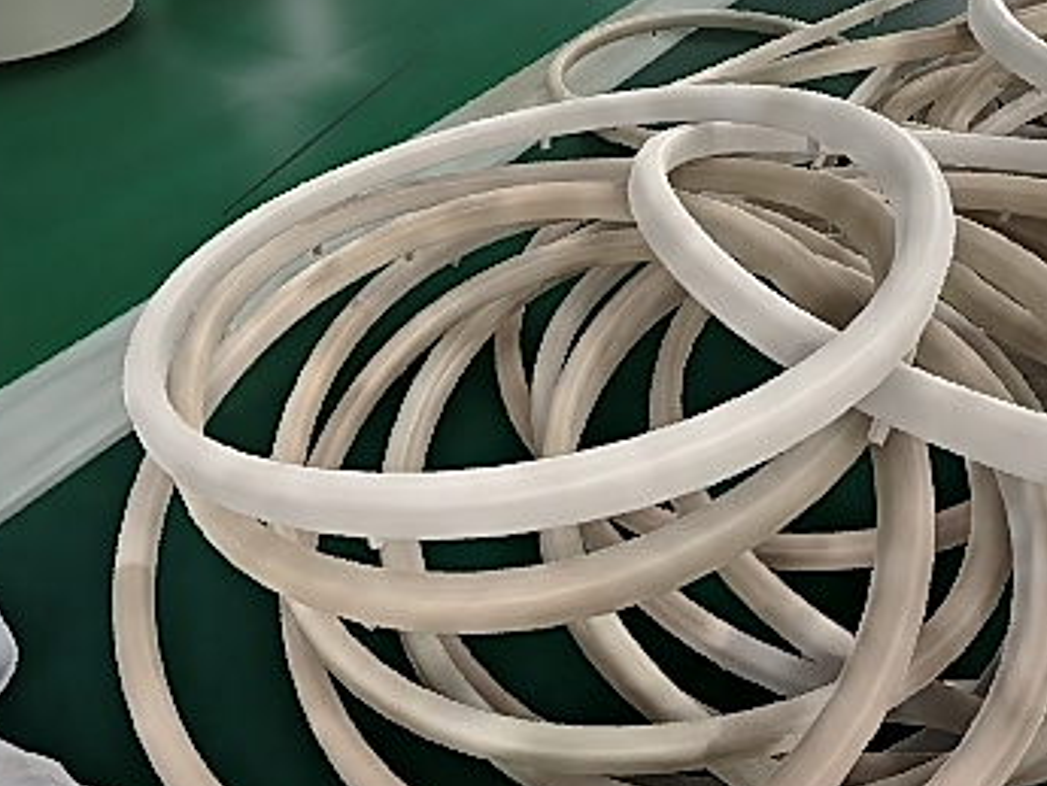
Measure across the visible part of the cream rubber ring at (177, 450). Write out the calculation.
True size ≈ 11.7 cm
Edge pixels: (132, 421), (952, 216)
Size in the image = √((952 - 132)² + (421 - 216)²) = 845 px
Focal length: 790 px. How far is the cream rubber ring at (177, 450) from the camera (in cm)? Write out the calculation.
Distance = focal length × true size / size in the image = 790 × 11.7 / 845 = 10.9 cm
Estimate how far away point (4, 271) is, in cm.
26.8
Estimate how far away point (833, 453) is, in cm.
9.9
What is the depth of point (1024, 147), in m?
0.177
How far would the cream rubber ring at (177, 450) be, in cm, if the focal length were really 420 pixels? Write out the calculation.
Distance = focal length × true size / size in the image = 420 × 11.7 / 845 = 5.8 cm
